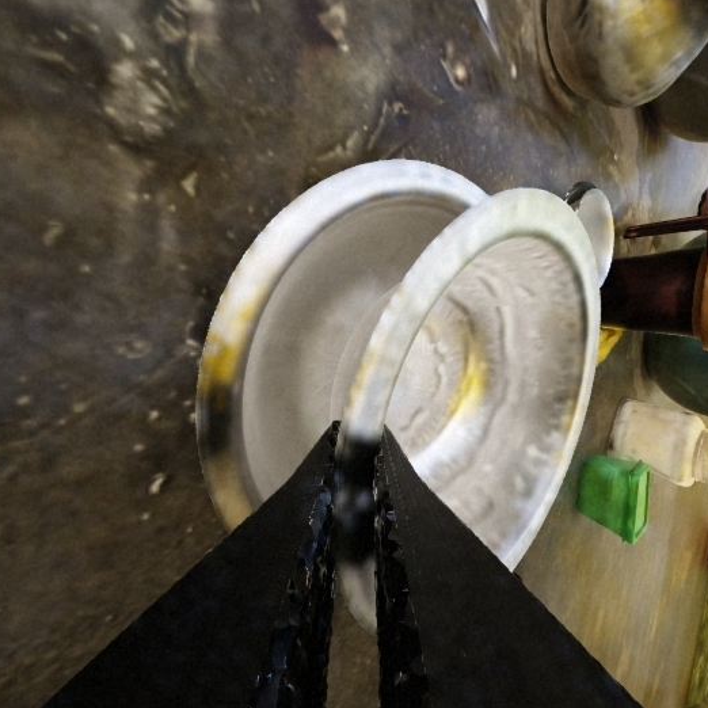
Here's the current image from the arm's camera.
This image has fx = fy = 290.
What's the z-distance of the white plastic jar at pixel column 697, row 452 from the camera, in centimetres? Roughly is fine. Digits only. 42
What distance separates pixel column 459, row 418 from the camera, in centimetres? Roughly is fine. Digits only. 19
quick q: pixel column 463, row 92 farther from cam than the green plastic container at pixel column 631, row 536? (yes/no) No.
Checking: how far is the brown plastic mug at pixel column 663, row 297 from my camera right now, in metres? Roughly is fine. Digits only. 0.32
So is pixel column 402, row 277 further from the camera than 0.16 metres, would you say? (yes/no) Yes.
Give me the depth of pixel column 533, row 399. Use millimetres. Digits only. 172
